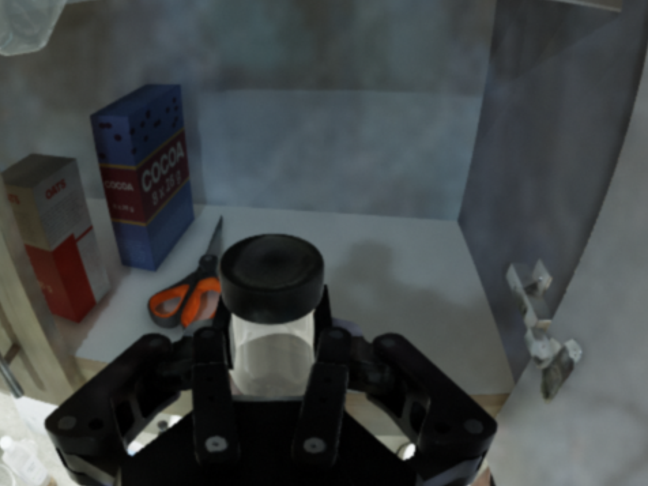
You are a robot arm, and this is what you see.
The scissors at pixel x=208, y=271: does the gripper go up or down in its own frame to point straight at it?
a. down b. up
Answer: a
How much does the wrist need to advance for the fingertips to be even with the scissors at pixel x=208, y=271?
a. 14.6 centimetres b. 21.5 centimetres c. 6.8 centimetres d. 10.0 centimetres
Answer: b
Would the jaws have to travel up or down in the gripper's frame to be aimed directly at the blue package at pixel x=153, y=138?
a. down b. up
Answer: b
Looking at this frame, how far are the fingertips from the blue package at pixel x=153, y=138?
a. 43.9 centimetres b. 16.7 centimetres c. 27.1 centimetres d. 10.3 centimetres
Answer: c
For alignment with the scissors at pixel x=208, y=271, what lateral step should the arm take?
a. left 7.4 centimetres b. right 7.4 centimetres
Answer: a
